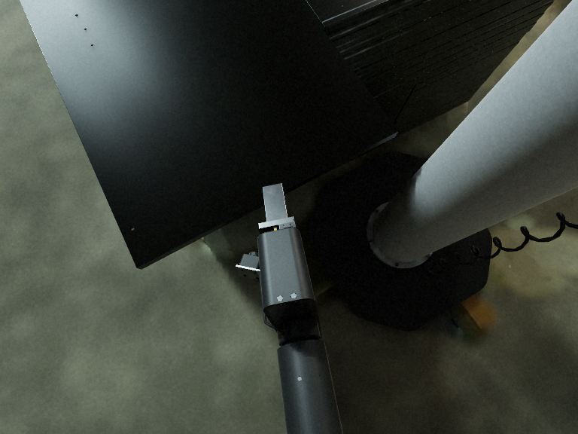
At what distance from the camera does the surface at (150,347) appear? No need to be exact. Its depth is about 95 cm.
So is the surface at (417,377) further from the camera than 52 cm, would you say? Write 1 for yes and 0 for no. 1
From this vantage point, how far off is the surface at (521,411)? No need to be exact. Somewhere near 92 cm.
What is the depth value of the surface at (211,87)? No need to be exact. Maybe 48 cm.
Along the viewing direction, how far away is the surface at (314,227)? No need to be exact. It's about 103 cm away.
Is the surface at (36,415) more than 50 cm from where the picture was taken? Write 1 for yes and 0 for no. 1
